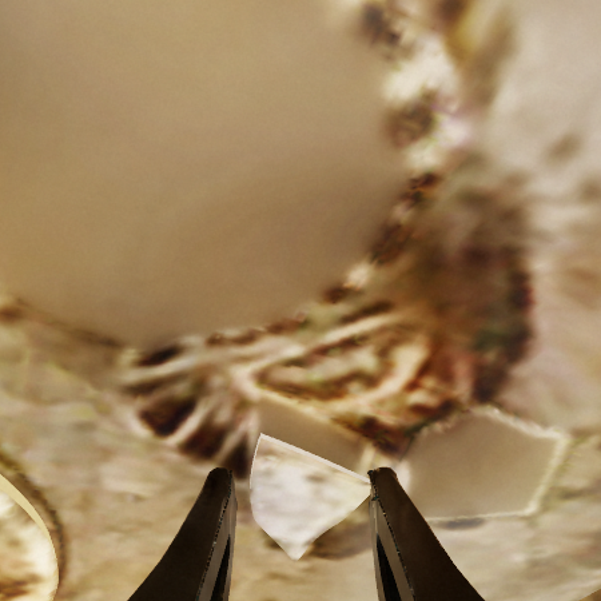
Estimate the camera's range to the surface at (410,139).
a. 14.6 cm
b. 7.5 cm
b
The surface at (8,155) closer than the surface at (434,460)?
a. Yes
b. No
a
Give me the range from the camera to the surface at (162,108).
a. 14.8 cm
b. 7.0 cm
c. 3.3 cm
d. 1.6 cm
b
